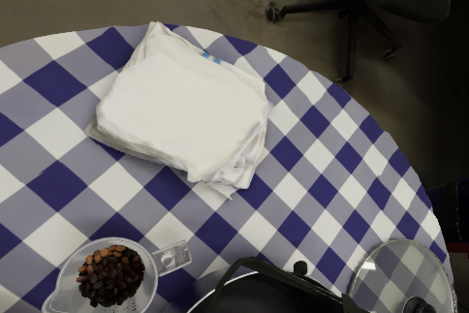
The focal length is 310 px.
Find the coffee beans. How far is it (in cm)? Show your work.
Pixel: (116, 264)
Edges: (94, 251), (126, 298)
Size in the image = sqrt((126 - 94)**2 + (298 - 251)**2) = 57 px
Real size ~ 6.2 cm
Distance from the camera = focal length * real size / size in the image = 310 * 6.2 / 57 = 33.7 cm
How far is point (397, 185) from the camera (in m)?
0.580
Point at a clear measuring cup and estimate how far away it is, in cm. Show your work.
Pixel: (73, 299)
Edges: (81, 246), (147, 308)
Size in the image = sqrt((147 - 81)**2 + (308 - 246)**2) = 91 px
Real size ~ 8.3 cm
Distance from the camera = focal length * real size / size in the image = 310 * 8.3 / 91 = 28.3 cm
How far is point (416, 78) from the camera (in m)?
1.764
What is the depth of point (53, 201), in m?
0.349
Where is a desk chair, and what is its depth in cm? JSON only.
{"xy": [434, 15], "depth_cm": 118.0}
